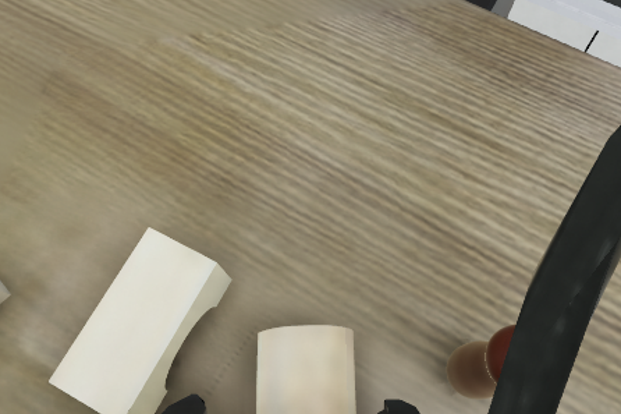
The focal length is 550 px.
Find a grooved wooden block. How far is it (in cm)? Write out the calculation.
Position in the image: (286, 413)
Edges: (256, 411), (356, 411)
Size in the image = 356 - 256 = 100 px
Physical size ≈ 3.3 cm
Depth = focal length * physical size / size in the image = 550 * 3.3 / 100 = 18.1 cm
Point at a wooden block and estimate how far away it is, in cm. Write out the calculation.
Position in the image: (142, 347)
Edges: (94, 409), (191, 249)
Size in the image = sqrt((191 - 94)^2 + (409 - 249)^2) = 187 px
Physical size ≈ 6.0 cm
Depth = focal length * physical size / size in the image = 550 * 6.0 / 187 = 17.6 cm
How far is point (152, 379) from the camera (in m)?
0.184
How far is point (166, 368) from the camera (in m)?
0.192
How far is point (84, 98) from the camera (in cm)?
25.0
